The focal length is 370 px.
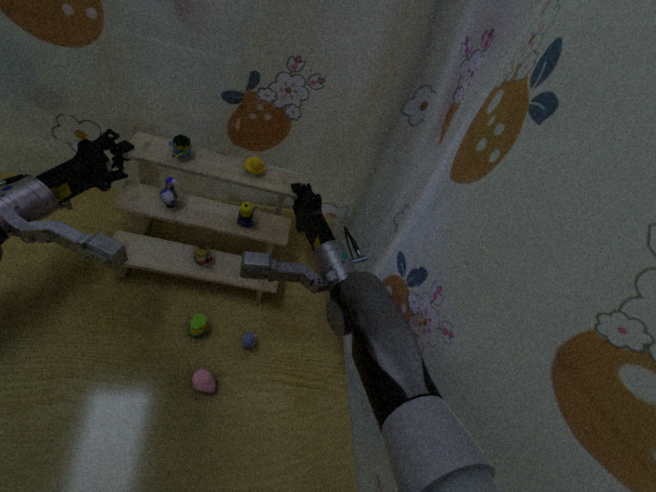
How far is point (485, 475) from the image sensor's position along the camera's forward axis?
1.094 ft

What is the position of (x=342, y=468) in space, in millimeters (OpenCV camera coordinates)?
(25, 358, 600)

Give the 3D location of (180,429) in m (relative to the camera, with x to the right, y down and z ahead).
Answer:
(-0.222, 0.278, 0.581)

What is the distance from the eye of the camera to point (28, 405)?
1.826 feet

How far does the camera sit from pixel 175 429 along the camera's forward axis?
22.83 inches

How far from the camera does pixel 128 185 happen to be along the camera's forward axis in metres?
0.67

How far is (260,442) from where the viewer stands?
23.46 inches

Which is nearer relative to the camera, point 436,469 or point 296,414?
point 436,469

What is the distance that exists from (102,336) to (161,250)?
165mm

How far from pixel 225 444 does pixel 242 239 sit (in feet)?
1.29

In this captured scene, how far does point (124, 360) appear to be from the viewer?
0.62 m

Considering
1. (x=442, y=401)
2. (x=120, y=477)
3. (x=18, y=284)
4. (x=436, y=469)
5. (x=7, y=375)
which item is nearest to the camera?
(x=436, y=469)

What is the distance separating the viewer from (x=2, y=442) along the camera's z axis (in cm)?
52.6

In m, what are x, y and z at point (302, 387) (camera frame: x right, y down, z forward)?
(-0.043, 0.249, 0.661)

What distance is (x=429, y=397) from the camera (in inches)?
15.57

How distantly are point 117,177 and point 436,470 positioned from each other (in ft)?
2.10

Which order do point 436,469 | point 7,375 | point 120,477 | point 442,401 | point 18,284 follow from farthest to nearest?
point 18,284
point 7,375
point 120,477
point 442,401
point 436,469

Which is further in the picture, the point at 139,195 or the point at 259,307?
the point at 259,307

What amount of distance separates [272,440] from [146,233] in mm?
462

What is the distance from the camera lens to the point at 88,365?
23.79 inches

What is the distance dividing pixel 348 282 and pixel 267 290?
211 millimetres

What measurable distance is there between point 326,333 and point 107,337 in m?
0.37

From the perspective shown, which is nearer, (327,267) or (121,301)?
(327,267)
